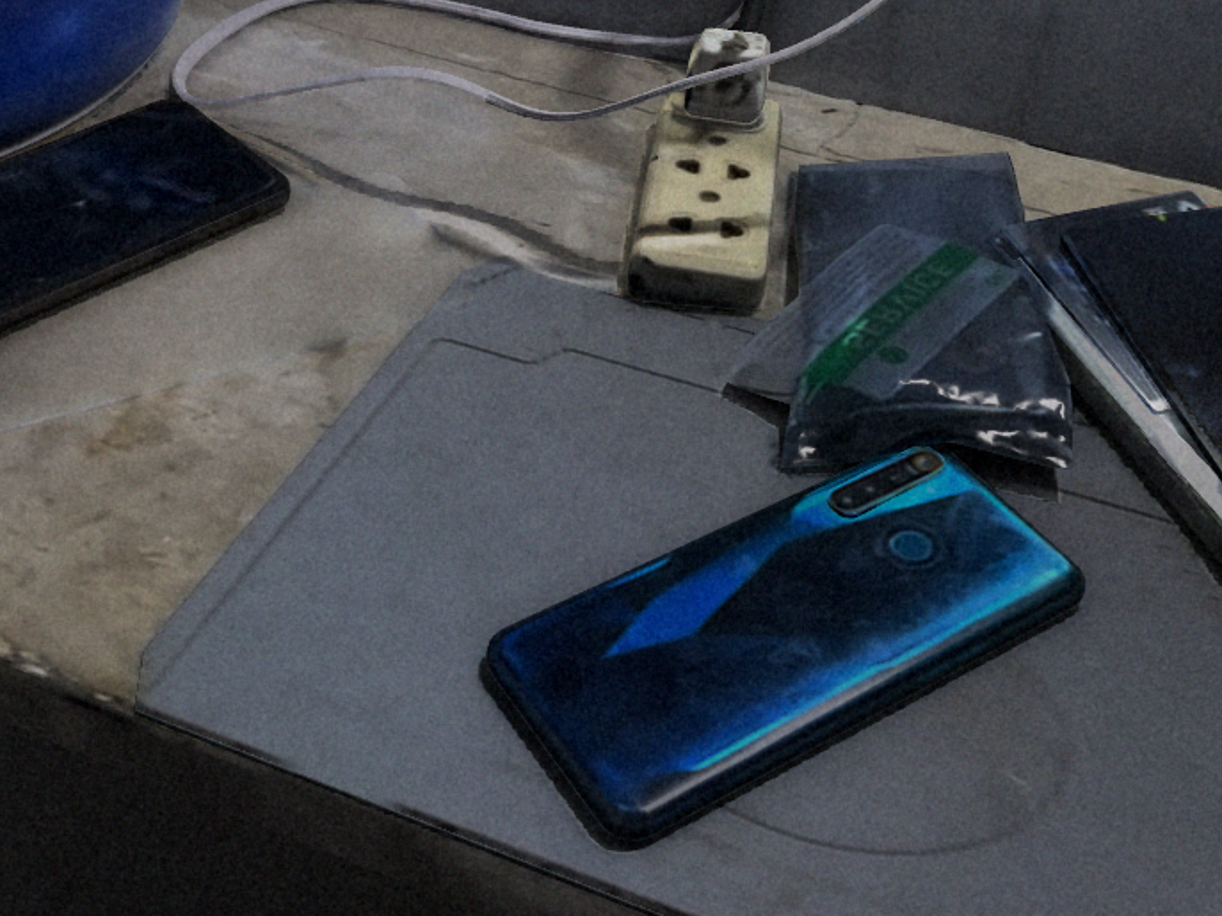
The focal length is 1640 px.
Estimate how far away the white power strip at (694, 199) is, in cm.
59.6
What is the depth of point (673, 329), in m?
0.558
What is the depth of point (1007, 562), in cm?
46.9
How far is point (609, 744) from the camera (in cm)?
42.1
